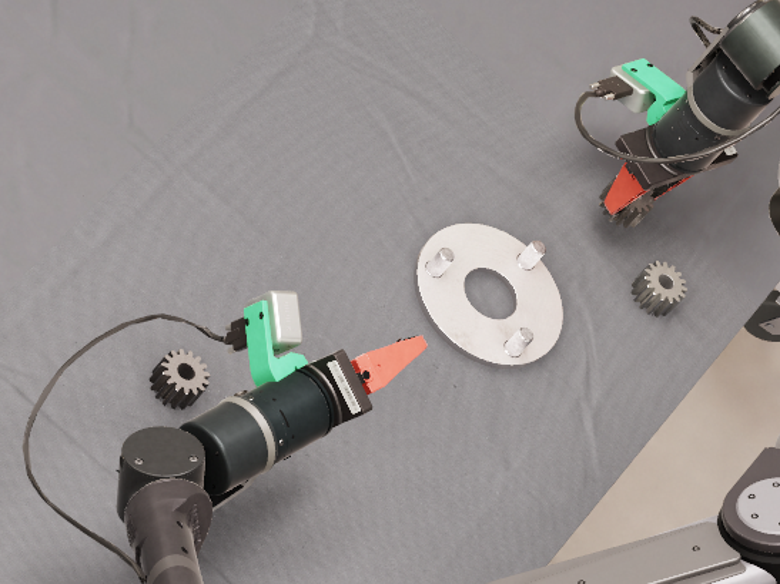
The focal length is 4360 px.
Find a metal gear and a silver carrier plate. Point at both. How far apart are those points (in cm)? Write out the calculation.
Metal gear: pixel (180, 390), depth ≈ 343.8 cm
Silver carrier plate: pixel (452, 319), depth ≈ 363.0 cm
Offset across the image ≈ 21.7 cm
Depth offset = 363.0 − 343.8 = 19.2 cm
Total distance = √(offset across the image² + depth offset²) = √(21.7² + 19.2²) = 29.0 cm
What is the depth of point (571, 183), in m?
3.79
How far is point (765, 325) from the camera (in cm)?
507.1
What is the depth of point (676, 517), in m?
4.90
